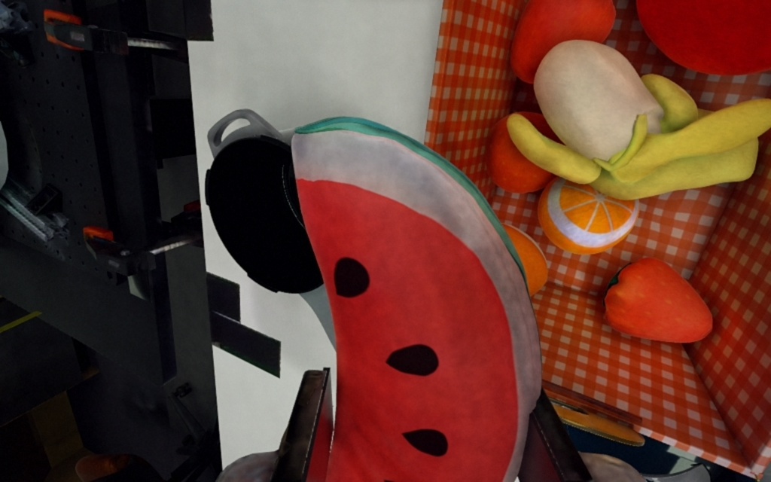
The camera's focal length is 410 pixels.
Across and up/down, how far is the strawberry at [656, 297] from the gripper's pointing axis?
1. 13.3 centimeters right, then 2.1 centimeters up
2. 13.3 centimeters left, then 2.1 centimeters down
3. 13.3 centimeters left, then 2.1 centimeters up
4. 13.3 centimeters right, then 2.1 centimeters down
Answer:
4.
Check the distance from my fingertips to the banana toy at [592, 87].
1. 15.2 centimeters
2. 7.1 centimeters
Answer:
1.
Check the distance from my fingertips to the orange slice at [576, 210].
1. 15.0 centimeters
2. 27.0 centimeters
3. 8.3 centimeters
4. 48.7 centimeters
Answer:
1.
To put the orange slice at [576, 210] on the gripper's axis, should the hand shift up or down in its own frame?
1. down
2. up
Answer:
2.
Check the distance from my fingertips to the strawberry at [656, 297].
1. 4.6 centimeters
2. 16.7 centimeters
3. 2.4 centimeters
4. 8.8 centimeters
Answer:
2.
